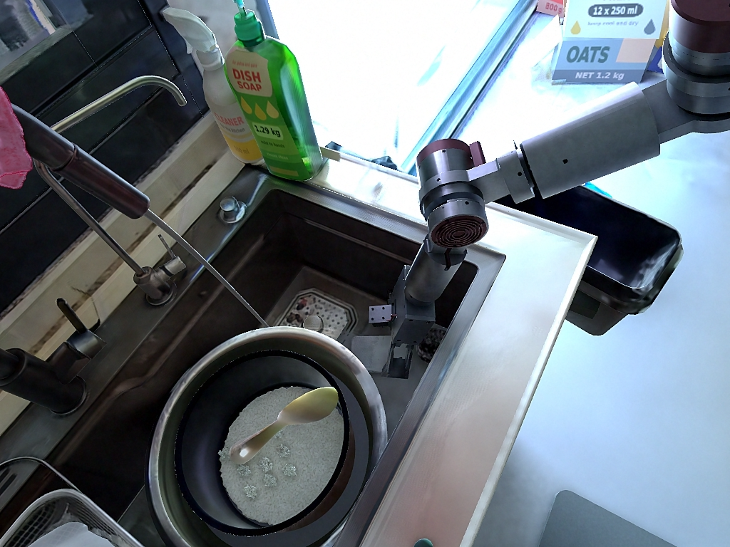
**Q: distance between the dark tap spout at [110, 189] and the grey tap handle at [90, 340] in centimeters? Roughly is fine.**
24 centimeters

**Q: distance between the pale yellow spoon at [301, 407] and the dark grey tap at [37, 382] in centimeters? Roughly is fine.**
31 centimeters

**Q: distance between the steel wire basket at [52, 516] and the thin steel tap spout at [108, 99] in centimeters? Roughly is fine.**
48 centimeters

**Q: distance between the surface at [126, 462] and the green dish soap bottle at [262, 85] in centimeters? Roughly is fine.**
57 centimeters

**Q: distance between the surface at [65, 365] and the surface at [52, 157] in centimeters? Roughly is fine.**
29 centimeters

